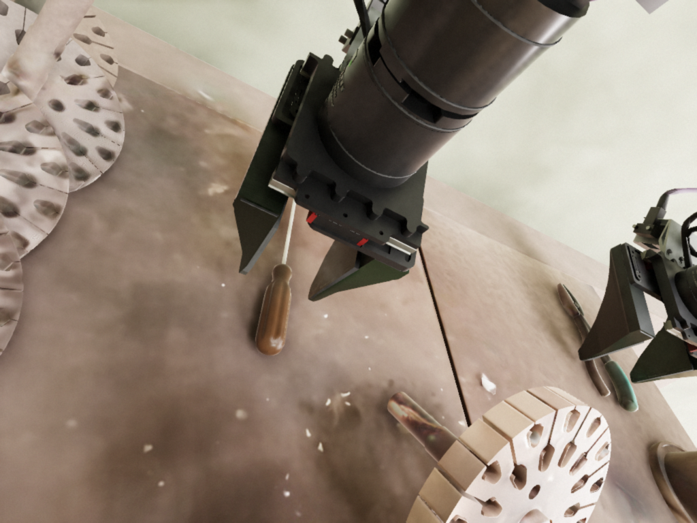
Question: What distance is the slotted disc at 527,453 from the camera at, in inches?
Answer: It's about 7.4 inches away.

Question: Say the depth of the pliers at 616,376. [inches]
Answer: Estimated at 19.0 inches.

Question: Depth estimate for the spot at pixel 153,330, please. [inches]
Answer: Somewhere near 9.6 inches.

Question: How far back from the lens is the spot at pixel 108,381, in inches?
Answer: I'd say 8.4 inches.

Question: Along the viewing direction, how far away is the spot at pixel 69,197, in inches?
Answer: It's about 10.8 inches away.

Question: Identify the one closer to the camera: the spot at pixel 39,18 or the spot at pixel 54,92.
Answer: The spot at pixel 39,18, it seems.

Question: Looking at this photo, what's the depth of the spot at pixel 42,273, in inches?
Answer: Around 9.2 inches.

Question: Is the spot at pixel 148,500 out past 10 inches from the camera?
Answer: nope

